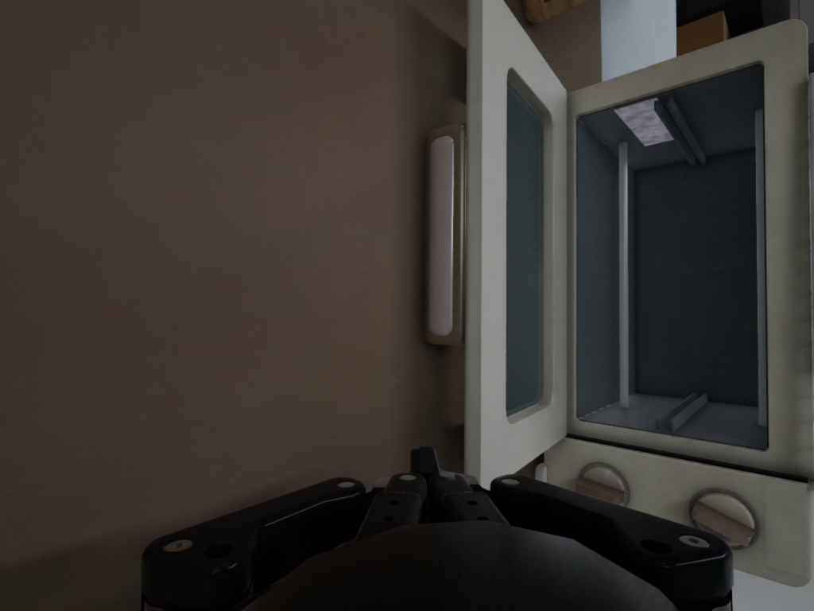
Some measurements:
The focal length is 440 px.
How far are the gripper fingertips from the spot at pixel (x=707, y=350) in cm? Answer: approximately 44.1 centimetres
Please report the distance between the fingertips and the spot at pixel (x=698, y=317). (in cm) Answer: approximately 44.4 centimetres
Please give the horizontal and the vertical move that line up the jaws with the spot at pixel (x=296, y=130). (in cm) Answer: left 5.9 centimetres / up 15.4 centimetres
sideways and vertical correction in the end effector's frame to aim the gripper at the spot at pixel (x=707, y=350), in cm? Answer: right 32.2 centimetres / up 3.5 centimetres
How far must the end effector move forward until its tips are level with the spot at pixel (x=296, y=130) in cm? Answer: approximately 2.3 centimetres
